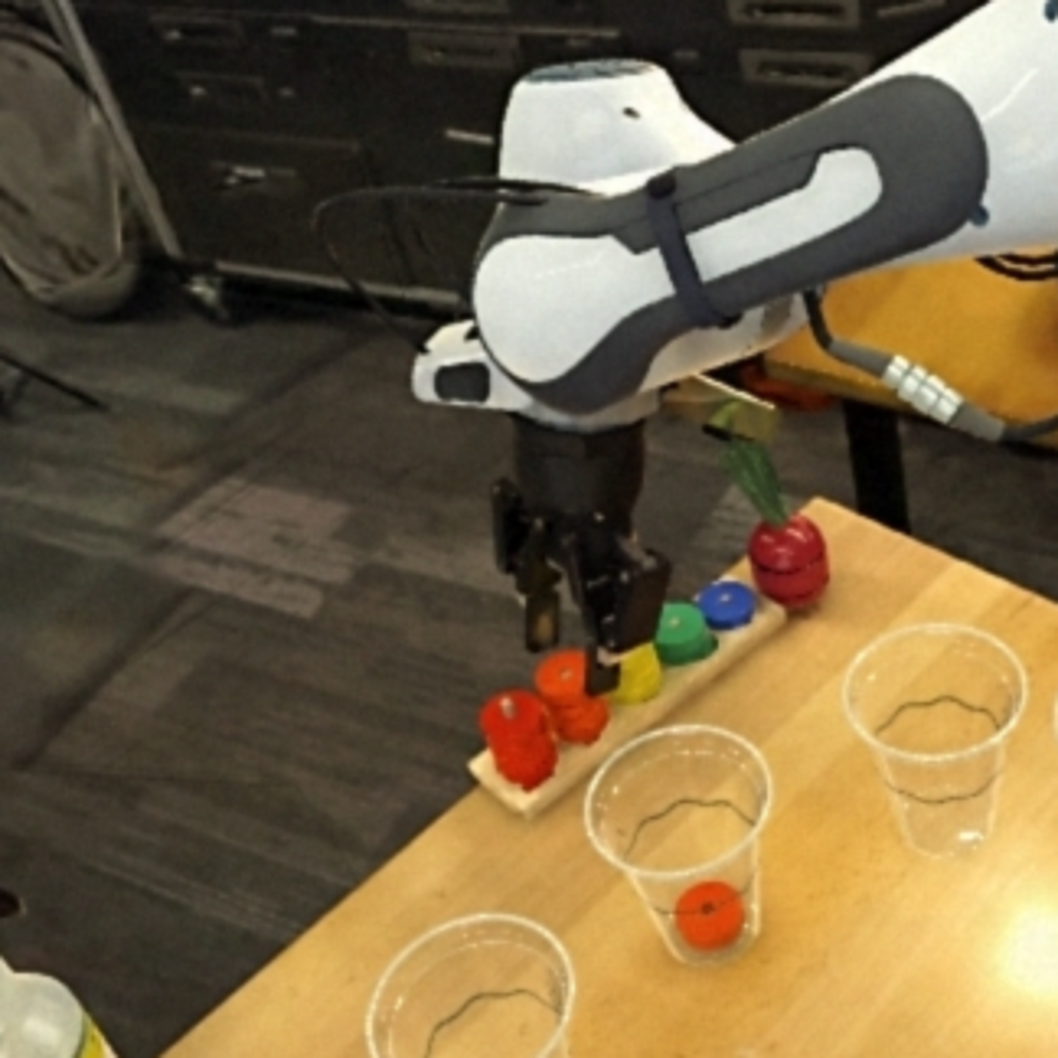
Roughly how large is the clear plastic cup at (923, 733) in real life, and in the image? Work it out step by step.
Physical size ≈ 11.5 cm
Edge pixels: (898, 828), (952, 624)
Size in pixels = √((952 - 898)² + (828 - 624)²) = 211 px
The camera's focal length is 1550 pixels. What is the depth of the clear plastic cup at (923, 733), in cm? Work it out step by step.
Depth = focal length · physical size / size in pixels = 1550 · 11.5 / 211 = 84.5 cm
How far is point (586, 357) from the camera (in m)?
0.65
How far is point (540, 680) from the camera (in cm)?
91.4
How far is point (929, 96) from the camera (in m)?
0.55
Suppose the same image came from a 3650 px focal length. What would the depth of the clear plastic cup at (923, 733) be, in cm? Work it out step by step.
Depth = focal length · physical size / size in pixels = 3650 · 11.5 / 211 = 198.9 cm
